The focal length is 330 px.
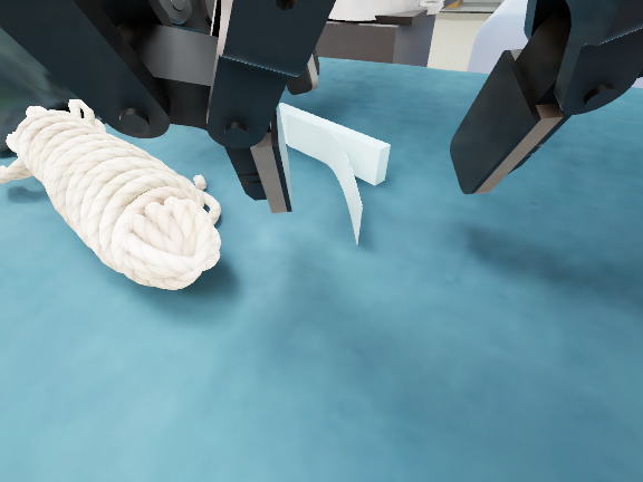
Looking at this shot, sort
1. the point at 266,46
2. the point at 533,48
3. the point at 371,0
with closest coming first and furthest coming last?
the point at 266,46, the point at 533,48, the point at 371,0

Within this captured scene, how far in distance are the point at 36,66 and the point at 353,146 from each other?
0.769ft

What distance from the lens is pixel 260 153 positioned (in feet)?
0.25

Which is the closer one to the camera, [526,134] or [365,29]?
[526,134]

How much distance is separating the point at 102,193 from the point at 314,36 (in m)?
0.09

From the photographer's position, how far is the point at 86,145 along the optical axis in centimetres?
11.8

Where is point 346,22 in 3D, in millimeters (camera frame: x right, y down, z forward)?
(31, -290, 434)

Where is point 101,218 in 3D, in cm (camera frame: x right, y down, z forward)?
(-6.9, -0.7, 9.8)

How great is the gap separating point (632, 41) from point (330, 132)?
0.11 meters

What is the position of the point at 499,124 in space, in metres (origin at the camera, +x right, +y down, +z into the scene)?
(0.046, -0.031, 0.089)

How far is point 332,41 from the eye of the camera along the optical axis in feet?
1.48

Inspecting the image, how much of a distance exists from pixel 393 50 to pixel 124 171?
409mm

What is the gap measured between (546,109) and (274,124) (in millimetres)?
62

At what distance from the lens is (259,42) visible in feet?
0.14

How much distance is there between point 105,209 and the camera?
0.09 m

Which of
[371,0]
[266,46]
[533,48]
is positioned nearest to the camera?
[266,46]

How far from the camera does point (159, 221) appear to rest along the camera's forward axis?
9.2 cm

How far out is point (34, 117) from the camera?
0.15 m

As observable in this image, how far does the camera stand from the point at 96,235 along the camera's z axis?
98 mm

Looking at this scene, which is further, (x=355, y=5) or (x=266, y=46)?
(x=355, y=5)

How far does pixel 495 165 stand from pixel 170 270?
96mm

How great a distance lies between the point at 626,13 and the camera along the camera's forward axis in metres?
0.05
